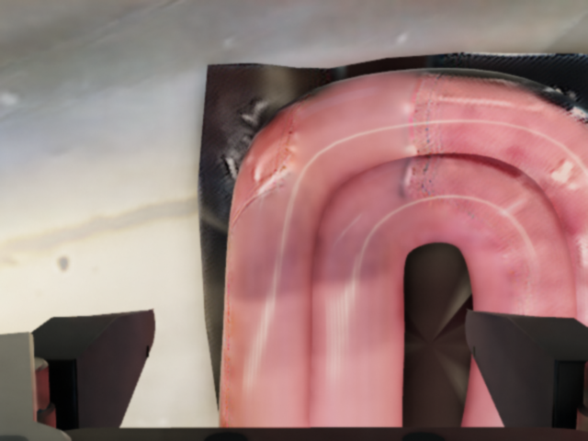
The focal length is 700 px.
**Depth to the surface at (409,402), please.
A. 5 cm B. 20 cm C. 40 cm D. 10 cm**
B.

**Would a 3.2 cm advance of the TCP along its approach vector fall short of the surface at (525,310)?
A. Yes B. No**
B.

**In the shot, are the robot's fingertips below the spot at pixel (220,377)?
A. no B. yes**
A.

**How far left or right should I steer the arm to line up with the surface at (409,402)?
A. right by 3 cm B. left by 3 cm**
A.

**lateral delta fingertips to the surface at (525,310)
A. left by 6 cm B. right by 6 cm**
B.

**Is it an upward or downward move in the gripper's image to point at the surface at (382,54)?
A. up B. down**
A.

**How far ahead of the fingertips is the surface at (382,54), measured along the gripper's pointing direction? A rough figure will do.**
3 cm

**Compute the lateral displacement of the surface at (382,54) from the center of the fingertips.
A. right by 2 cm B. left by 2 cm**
A.

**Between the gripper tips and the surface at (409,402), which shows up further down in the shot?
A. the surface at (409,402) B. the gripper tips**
A.

